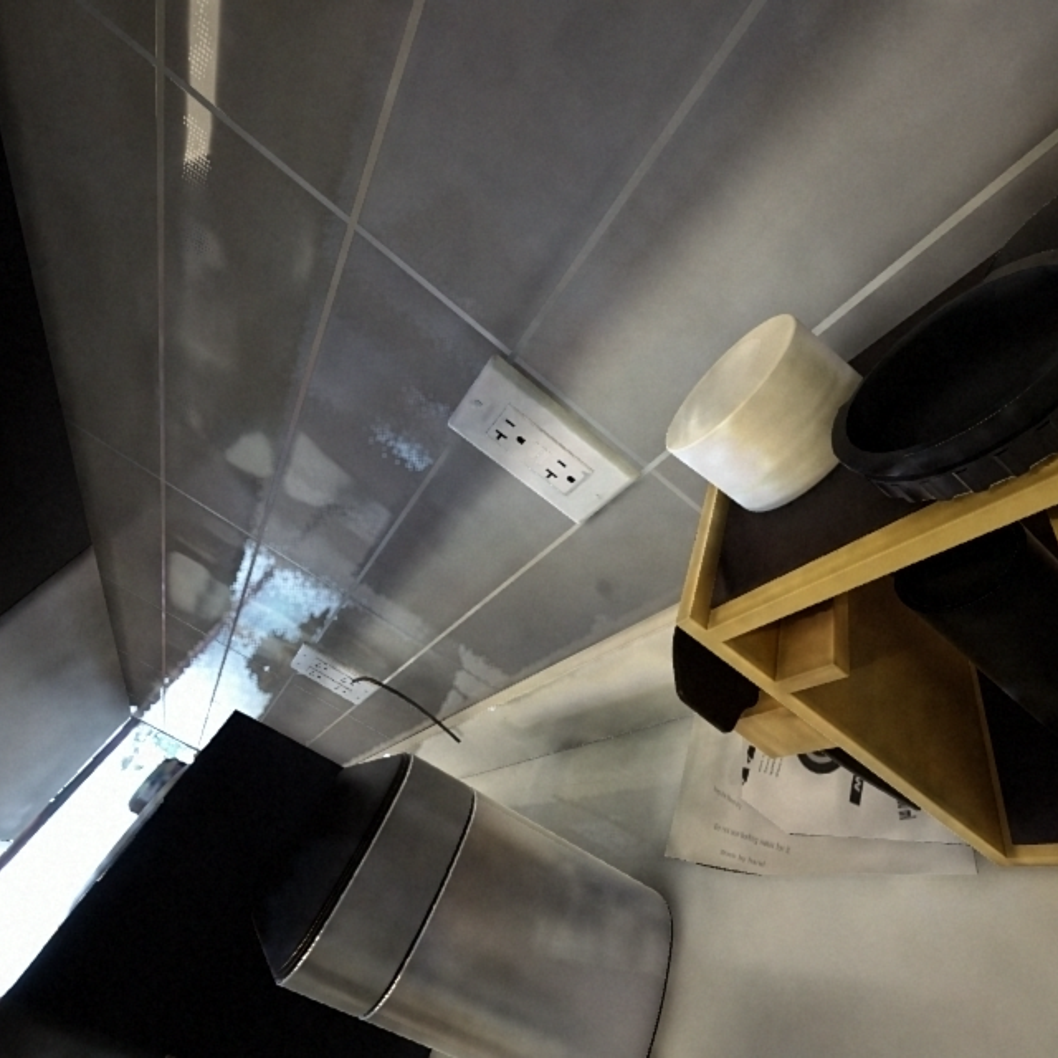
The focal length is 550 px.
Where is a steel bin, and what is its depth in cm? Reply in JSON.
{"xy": [400, 873], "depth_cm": 29.3}
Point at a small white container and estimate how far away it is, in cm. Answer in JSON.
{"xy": [784, 402], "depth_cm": 17.7}
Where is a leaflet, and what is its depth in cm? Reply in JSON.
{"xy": [700, 825], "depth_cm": 40.3}
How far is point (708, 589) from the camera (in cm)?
20.7
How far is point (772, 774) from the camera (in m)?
0.377
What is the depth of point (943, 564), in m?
0.237
